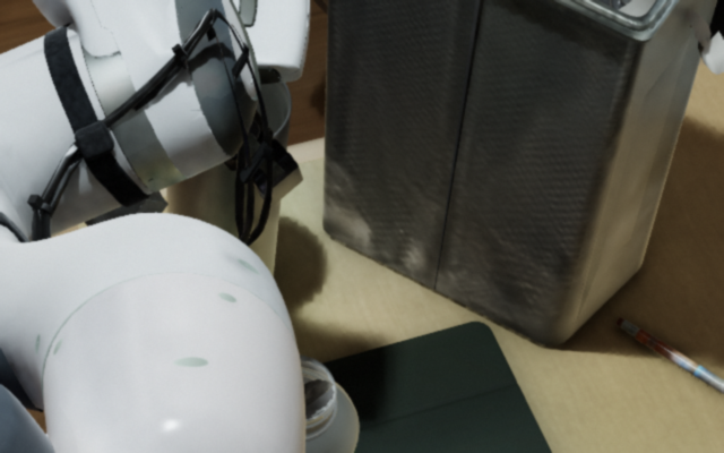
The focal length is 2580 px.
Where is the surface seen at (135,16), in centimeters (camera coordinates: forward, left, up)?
(127.9, 11.3, 10.4)

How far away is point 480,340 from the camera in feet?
5.701

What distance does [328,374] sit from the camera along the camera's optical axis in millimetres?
1520

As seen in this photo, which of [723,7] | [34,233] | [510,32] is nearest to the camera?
[34,233]

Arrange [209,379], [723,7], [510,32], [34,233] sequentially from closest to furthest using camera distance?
[209,379] < [34,233] < [510,32] < [723,7]

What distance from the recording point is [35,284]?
112.7 centimetres

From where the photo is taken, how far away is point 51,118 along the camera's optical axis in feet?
4.200

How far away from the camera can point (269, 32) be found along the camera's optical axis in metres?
1.403

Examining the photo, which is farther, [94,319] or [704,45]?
[704,45]

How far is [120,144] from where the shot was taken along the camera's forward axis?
4.208ft

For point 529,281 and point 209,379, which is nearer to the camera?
point 209,379

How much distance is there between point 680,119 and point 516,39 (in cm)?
19.6

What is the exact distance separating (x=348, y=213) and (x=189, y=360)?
0.737 m

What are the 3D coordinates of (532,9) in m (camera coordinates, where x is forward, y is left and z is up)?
(1.495, -0.099, 0.126)

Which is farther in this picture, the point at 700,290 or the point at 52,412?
the point at 700,290

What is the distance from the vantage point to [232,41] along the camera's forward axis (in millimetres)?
1309

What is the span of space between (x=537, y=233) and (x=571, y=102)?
0.467 ft

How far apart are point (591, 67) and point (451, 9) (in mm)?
93

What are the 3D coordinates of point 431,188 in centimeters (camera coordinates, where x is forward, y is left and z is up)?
(168.4, -4.5, 2.5)

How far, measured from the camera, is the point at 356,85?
1645 millimetres

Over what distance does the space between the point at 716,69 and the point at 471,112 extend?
0.523ft

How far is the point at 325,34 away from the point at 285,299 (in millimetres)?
1212

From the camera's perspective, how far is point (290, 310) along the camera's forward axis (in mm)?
1757
